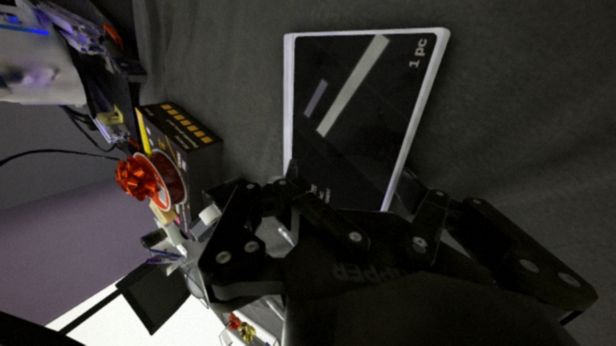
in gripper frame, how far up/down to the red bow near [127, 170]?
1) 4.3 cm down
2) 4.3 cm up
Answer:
1
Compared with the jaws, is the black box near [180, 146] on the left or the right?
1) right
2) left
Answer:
2
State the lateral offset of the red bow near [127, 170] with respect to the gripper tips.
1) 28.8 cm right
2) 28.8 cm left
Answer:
2
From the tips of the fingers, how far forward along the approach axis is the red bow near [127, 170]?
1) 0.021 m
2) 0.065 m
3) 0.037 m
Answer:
2
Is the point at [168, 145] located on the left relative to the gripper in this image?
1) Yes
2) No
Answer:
1
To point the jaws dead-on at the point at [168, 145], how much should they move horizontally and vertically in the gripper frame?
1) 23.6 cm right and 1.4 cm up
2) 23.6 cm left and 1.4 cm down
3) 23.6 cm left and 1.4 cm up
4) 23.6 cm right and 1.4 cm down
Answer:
2
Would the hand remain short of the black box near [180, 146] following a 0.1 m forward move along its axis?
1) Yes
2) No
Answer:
2
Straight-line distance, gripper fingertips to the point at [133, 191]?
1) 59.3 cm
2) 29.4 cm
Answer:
2
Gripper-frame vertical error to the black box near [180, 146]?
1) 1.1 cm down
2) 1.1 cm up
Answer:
1
